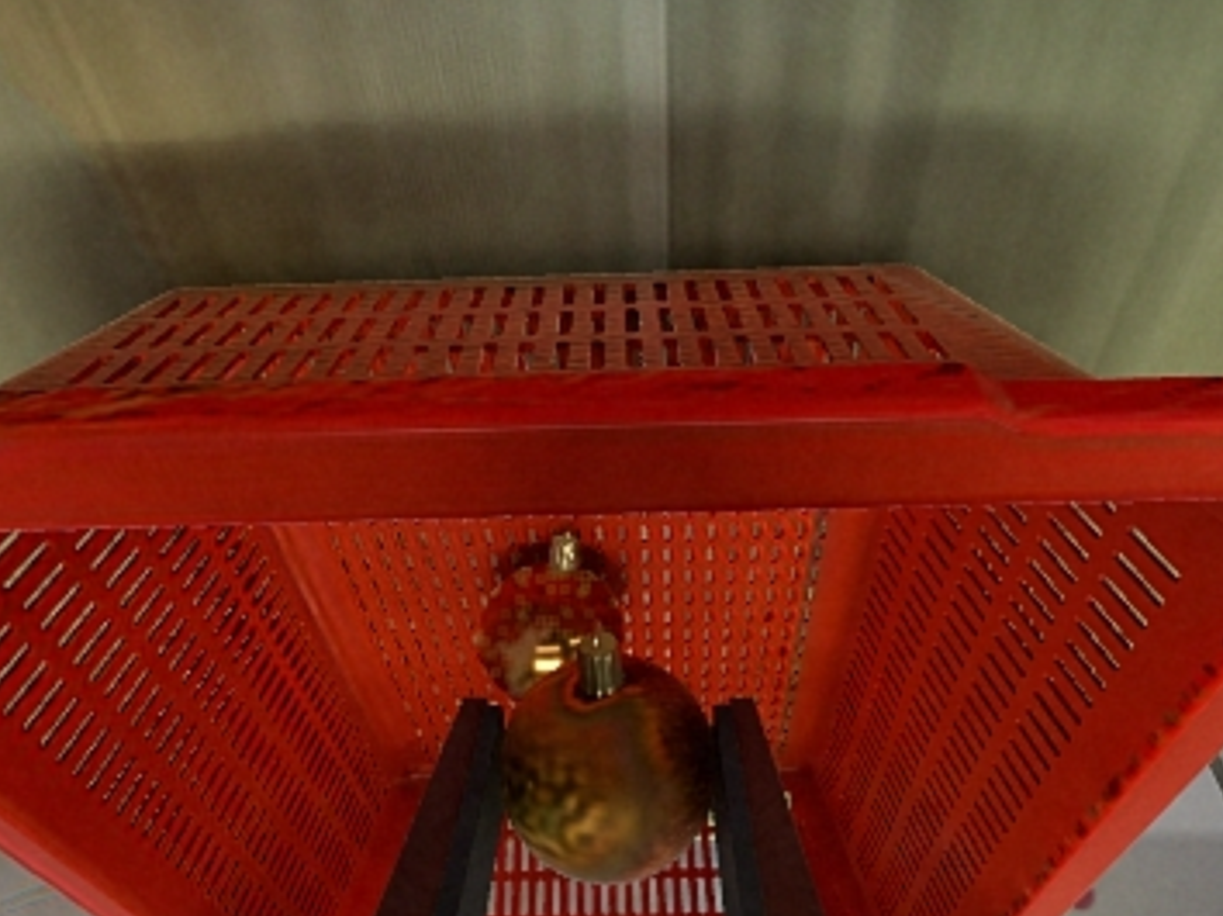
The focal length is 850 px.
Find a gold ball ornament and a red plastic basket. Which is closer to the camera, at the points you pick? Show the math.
Gold ball ornament: at (599, 727), depth ≈ 13.5 cm
Red plastic basket: at (979, 762), depth ≈ 24.2 cm
Depths: 13.5 < 24.2
Closer: gold ball ornament
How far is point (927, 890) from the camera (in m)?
0.298
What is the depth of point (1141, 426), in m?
0.109
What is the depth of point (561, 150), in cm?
19.6
